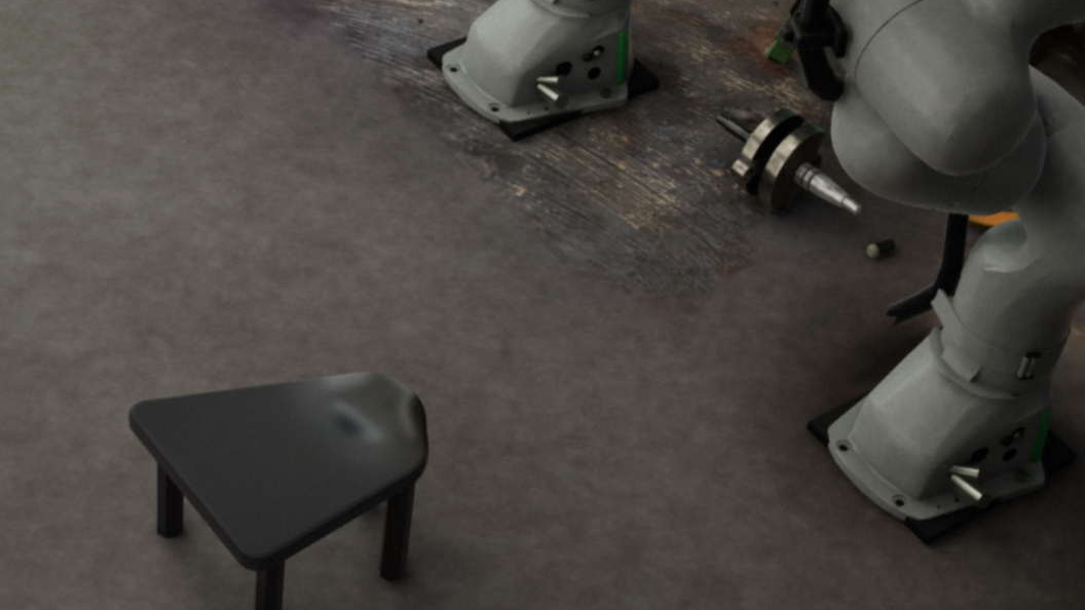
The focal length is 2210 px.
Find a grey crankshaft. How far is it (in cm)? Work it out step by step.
Location: (767, 159)
Edges: (783, 109), (792, 200)
Size in the image = √((792 − 783)² + (200 − 109)²) = 91 px
True size ≈ 10.3 cm
Depth = focal length × true size / size in the image = 2210 × 10.3 / 91 = 250.1 cm
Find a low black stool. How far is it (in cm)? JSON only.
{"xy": [342, 456], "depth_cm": 182.9}
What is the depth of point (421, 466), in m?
1.838
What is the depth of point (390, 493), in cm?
182.0
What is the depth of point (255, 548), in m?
1.743
